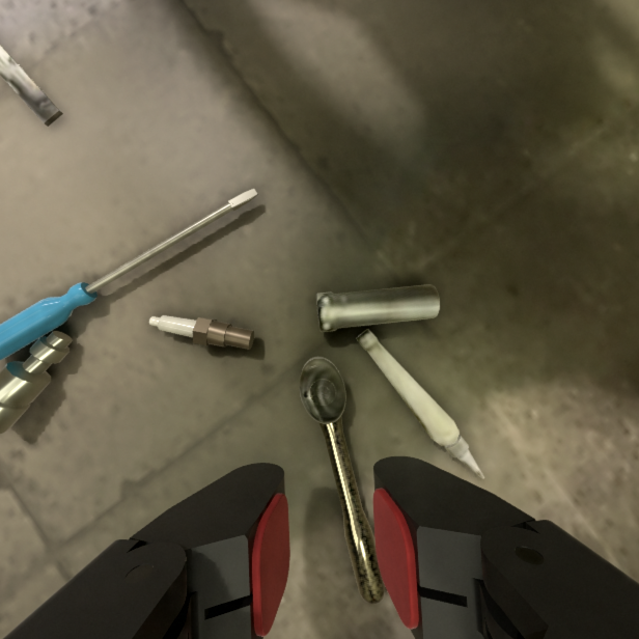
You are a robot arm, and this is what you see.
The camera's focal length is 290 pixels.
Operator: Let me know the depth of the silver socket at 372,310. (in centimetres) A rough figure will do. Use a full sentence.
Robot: In camera coordinates, the silver socket at 372,310 has a depth of 18 cm.
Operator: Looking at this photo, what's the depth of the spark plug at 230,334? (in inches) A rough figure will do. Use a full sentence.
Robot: The spark plug at 230,334 is at a depth of 7 in.
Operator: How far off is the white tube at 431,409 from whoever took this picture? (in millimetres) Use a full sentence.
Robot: Looking through the camera, the white tube at 431,409 is about 188 mm away.
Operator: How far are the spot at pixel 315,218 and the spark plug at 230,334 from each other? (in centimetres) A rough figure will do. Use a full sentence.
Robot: Measured point to point, the spot at pixel 315,218 and the spark plug at 230,334 are 10 cm apart.
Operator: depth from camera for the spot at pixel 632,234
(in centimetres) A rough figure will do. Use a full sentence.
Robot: The spot at pixel 632,234 is at a depth of 21 cm.
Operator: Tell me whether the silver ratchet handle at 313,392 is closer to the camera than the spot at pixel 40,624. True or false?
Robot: false
